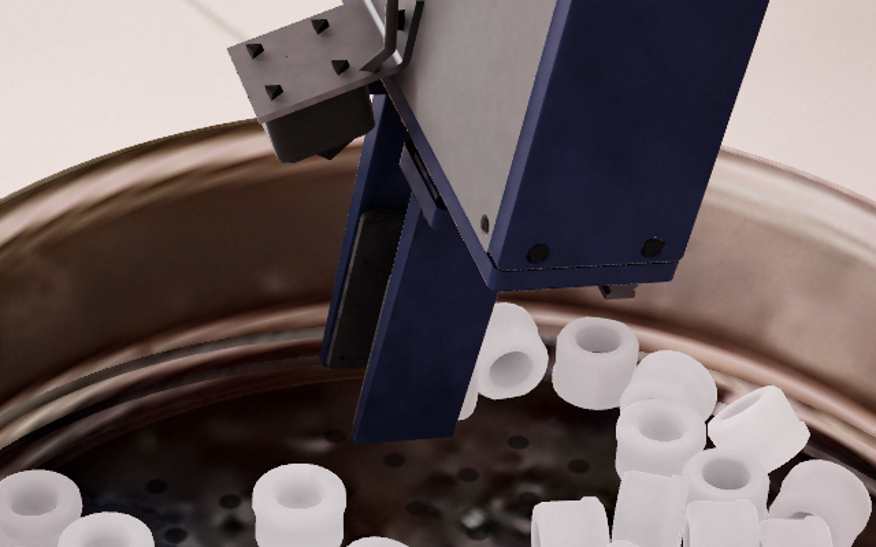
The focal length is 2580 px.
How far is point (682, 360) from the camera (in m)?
0.701
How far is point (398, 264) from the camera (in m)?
0.615
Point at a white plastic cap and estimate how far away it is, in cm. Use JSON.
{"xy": [752, 432], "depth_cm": 67.9}
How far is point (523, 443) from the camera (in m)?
0.704
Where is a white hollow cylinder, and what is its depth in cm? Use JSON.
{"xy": [589, 335], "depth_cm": 72.1}
